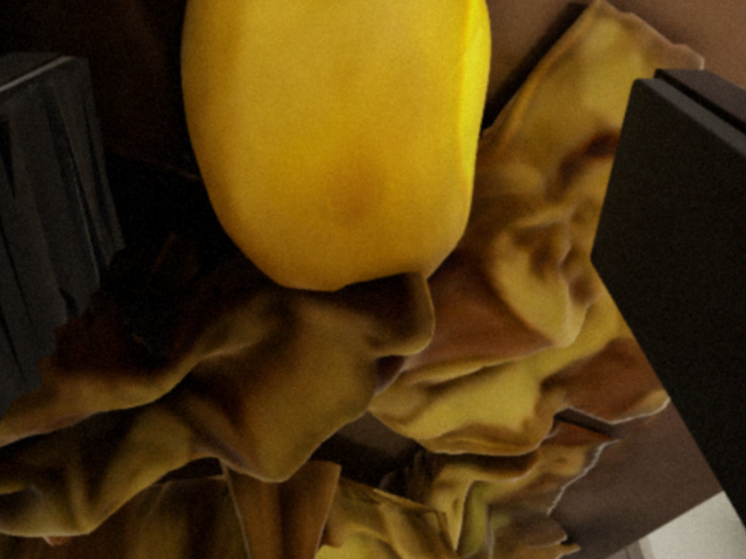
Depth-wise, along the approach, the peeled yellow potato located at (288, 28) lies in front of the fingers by 1.2 cm.
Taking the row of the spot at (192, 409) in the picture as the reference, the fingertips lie above it.
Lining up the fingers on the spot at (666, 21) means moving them 6.0 cm right and 1.0 cm up.
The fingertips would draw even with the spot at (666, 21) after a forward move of 4.9 cm.
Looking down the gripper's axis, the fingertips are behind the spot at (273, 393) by 1.8 cm.
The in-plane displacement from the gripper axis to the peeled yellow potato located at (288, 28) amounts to 1.0 cm left and 1.6 cm up.
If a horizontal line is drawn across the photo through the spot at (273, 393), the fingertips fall above it.
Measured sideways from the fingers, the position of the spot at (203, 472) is 6.4 cm left.
